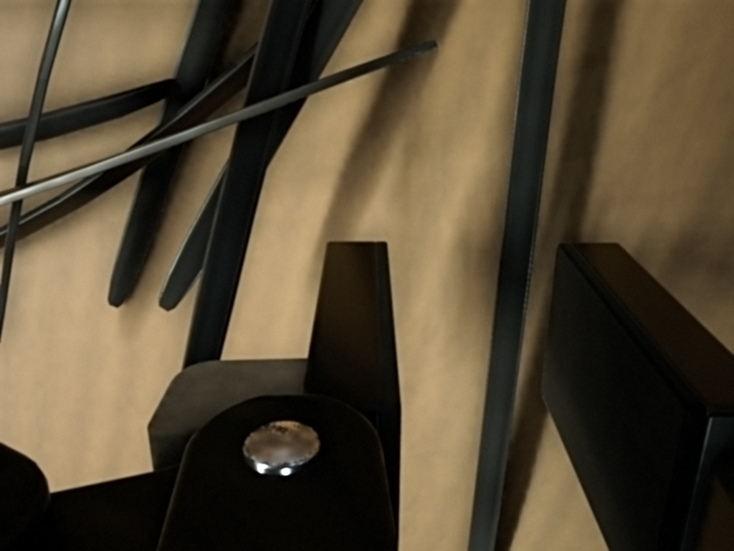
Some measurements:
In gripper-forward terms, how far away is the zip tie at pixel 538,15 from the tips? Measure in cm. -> 0.8 cm in the pointing direction.
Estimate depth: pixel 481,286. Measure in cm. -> Somewhere near 10.6 cm.
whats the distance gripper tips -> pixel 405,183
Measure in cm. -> Close to 2.4 cm.
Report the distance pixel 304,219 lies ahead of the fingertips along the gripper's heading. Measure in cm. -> Close to 2.0 cm.
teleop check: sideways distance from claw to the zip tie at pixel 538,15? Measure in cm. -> It's 0.8 cm right.
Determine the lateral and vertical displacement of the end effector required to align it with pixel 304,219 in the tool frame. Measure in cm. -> Roughly 2.1 cm left and 0.7 cm up.
